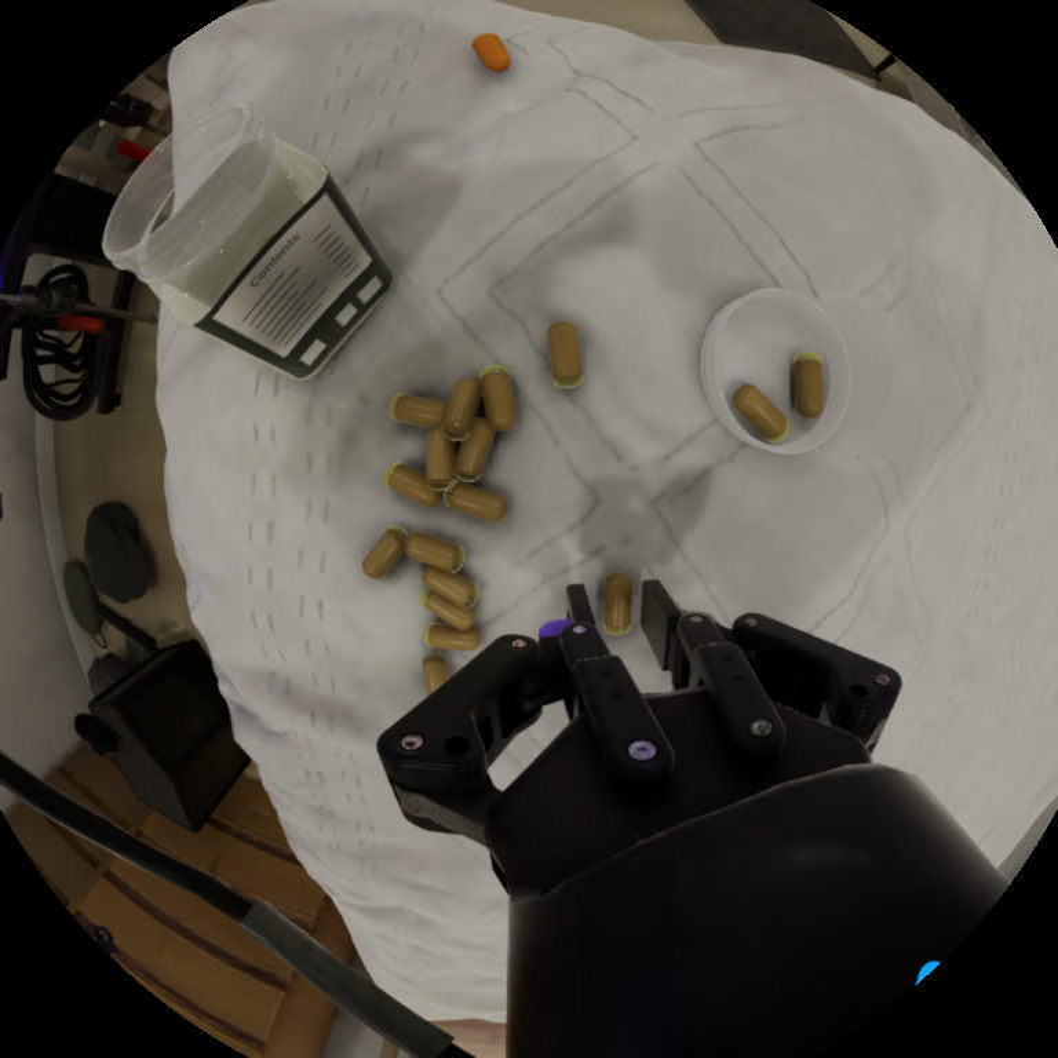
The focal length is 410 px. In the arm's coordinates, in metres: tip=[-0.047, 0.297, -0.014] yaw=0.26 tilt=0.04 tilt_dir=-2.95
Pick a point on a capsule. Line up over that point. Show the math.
Capsule: at (500, 415)
Where the gripper would land: (610, 601)
Error right in the image ≈ -0.041 m
Error up in the image ≈ 0.078 m
Image right, in the arm's axes = (cos(yaw), sin(yaw)) = (cos(0.26), sin(0.26)) = (0.966, 0.257)
Image up, in the arm's axes = (-sin(yaw), cos(yaw)) = (-0.257, 0.966)
Move = error right · image right + error up · image up = -0.041 · (0.966, 0.257) + 0.078 · (-0.257, 0.966) = (-0.060, 0.065) m
New position = tip + move = (-0.047, 0.297) + (-0.060, 0.065) = (-0.107, 0.362) m
Distance to move = √((-0.060)² + 0.065²) = 0.088 m
Already lined up (within 0.02 m)? 0.088 ≥ 0.02, so no
